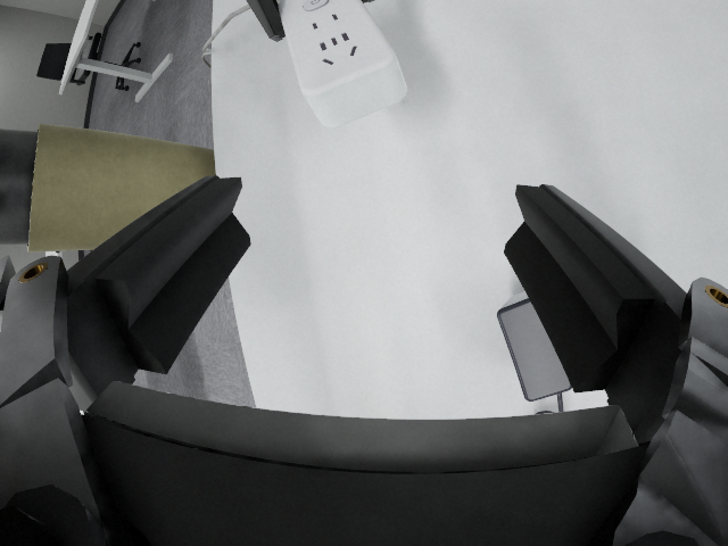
### how far away is the spot at pixel 504,279 from the camera in this shot
[a] 22.8 cm
[b] 14.0 cm
[c] 8.6 cm
[d] 37.3 cm
[a] 22.8 cm

### At what distance from the camera does the white power strip at 339,85 appear?
[a] 7.5 cm
[b] 29.5 cm
[c] 3.8 cm
[d] 14.9 cm
[d] 14.9 cm

### Find the distance between the spot at pixel 539,250 and the camera.
[a] 12.9 cm
[b] 5.0 cm
[c] 8.0 cm
[c] 8.0 cm

### How far are the spot at pixel 315,389 and the white power strip at 339,85 from each other?
[a] 219.4 cm
[b] 55.0 cm
[c] 27.5 cm
[d] 109.9 cm
[c] 27.5 cm

### If you measured from the camera, would the spot at pixel 513,83 or the spot at pixel 315,389 be closer?
[a] the spot at pixel 315,389
[b] the spot at pixel 513,83
[b] the spot at pixel 513,83

### Can you tell me which is farther away, the spot at pixel 320,265 or the spot at pixel 668,83?
[a] the spot at pixel 320,265
[b] the spot at pixel 668,83
[a] the spot at pixel 320,265

